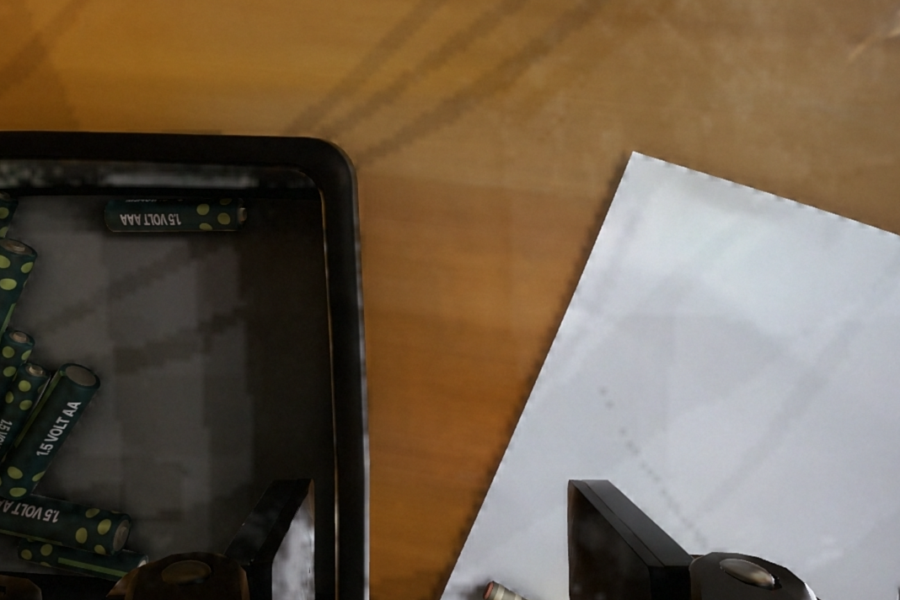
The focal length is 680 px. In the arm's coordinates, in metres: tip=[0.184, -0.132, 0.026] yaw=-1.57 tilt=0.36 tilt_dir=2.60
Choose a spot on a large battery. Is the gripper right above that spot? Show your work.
Large battery: pixel (23, 458)
Where the gripper would land: (485, 315)
Error right in the picture ≈ -0.148 m
Error up in the picture ≈ -0.049 m
Picture right, in the arm's axes = (cos(yaw), sin(yaw)) = (cos(-1.57), sin(-1.57)) = (0.001, -1.000)
Picture up, in the arm's axes = (-sin(yaw), cos(yaw)) = (1.000, 0.001)
Move = error right × picture right + error up × picture up = -0.148 × (0.001, -1.000) + (-0.049) × (1.000, 0.001) = (-0.049, 0.148) m
Goal = tip + move = (0.184, -0.132) + (-0.049, 0.148) = (0.135, 0.016) m
Distance to move = √((-0.049)² + 0.148²) = 0.156 m
Lined up (within 0.02 m)? 0.156 ≥ 0.02, so no
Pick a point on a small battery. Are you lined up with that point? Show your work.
Small battery: pixel (205, 219)
Where the gripper would land: (485, 315)
Error right in the picture ≈ -0.087 m
Error up in the picture ≈ 0.030 m
Picture right, in the arm's axes = (cos(yaw), sin(yaw)) = (cos(-1.57), sin(-1.57)) = (0.001, -1.000)
Picture up, in the arm's axes = (-sin(yaw), cos(yaw)) = (1.000, 0.001)
Move = error right × picture right + error up × picture up = -0.087 × (0.001, -1.000) + 0.030 × (1.000, 0.001) = (0.030, 0.087) m
Goal = tip + move = (0.184, -0.132) + (0.030, 0.087) = (0.214, -0.045) m
Distance to move = √(0.030² + 0.087²) = 0.092 m
Lined up (within 0.02 m)? 0.092 ≥ 0.02, so no
